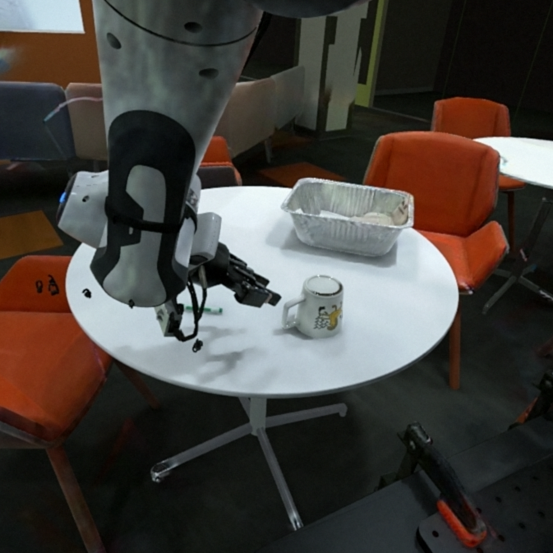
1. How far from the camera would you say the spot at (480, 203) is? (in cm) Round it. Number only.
178
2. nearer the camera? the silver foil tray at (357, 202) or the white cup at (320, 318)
white cup
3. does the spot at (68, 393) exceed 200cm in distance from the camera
no
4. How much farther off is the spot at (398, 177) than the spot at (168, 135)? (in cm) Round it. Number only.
162
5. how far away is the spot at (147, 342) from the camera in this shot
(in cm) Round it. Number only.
74
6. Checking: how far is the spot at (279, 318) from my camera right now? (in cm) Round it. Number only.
82
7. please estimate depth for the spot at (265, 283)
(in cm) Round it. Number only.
74
